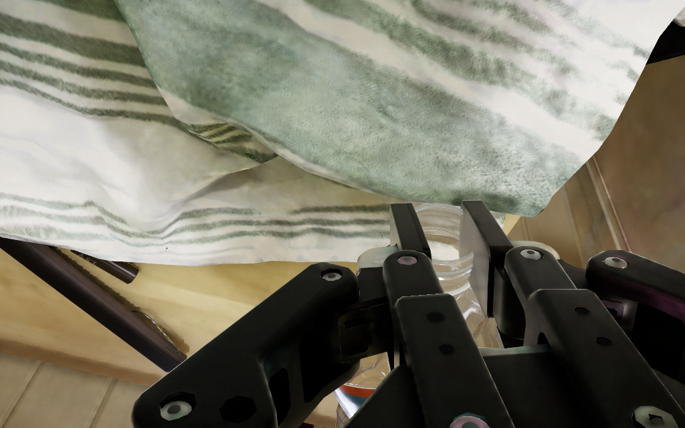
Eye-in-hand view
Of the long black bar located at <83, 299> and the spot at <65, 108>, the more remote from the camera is the long black bar located at <83, 299>.
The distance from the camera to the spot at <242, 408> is 8.6 cm.
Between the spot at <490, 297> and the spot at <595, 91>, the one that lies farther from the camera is the spot at <595, 91>.
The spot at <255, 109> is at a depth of 24.3 cm.
